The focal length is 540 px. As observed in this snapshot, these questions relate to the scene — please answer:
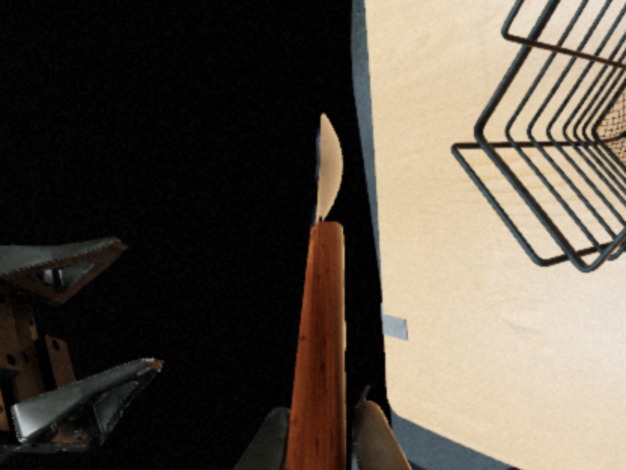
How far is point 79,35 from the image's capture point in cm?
125.0

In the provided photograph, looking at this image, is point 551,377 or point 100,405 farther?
point 551,377

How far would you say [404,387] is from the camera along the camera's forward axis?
1.671 feet

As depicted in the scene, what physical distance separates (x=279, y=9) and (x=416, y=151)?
4.064 feet

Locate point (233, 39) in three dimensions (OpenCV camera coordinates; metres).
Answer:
(-0.230, -0.549, 1.468)

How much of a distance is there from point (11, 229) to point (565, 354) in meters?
1.240

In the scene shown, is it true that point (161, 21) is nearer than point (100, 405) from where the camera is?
No

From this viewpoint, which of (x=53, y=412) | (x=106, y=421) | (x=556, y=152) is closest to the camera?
(x=53, y=412)

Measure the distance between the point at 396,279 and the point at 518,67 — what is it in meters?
0.324

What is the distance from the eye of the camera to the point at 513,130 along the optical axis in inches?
14.27

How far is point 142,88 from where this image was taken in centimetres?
133.6

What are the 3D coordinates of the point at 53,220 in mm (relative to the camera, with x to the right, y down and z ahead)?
(-635, -19, 1234)

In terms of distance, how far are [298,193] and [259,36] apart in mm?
474

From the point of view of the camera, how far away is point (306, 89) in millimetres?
1595

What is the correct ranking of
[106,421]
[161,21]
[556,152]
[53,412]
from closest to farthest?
[53,412], [106,421], [556,152], [161,21]

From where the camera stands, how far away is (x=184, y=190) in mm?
1389

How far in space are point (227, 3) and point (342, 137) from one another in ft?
1.745

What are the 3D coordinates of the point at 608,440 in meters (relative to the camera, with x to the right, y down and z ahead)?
(0.192, 0.143, 0.309)

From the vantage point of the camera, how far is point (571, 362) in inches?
13.22

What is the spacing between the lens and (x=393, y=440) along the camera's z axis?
82mm

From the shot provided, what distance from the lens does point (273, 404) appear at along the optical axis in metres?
1.464

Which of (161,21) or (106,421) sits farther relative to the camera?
(161,21)

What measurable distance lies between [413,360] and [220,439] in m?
1.077
